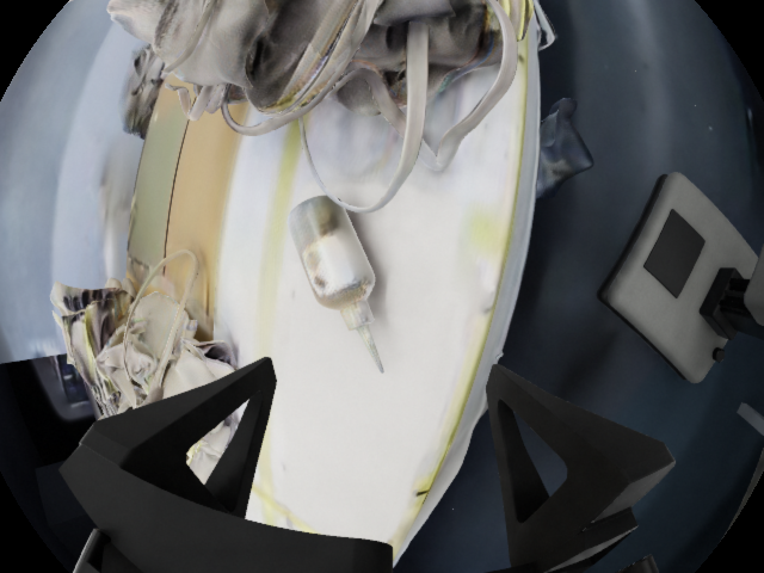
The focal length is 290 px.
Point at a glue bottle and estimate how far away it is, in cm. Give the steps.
Location: (320, 239)
Edges: (308, 199), (352, 304)
Apparent size = sqrt((352 - 308)^2 + (304 - 199)^2) = 114 px
True size: about 10.5 cm
Depth = focal length * true size / apparent size = 290 * 10.5 / 114 = 26.7 cm
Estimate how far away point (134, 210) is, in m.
0.69
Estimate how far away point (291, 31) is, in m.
0.15
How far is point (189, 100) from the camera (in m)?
0.26
